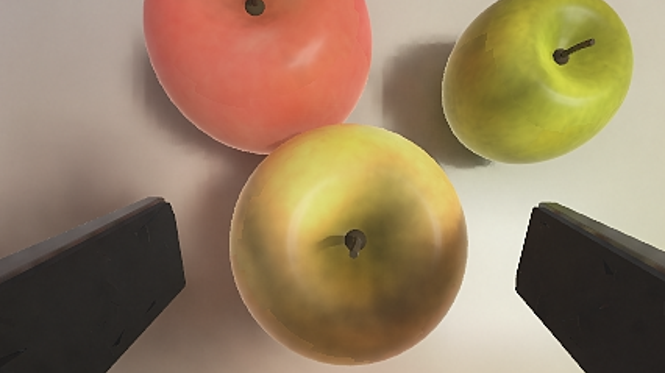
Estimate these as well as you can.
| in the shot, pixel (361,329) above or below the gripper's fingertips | below |
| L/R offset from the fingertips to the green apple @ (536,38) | right 0.060 m |
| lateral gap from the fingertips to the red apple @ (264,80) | left 0.024 m |
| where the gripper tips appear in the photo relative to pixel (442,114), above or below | below |
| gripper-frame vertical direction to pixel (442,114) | up |
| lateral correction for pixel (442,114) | right |
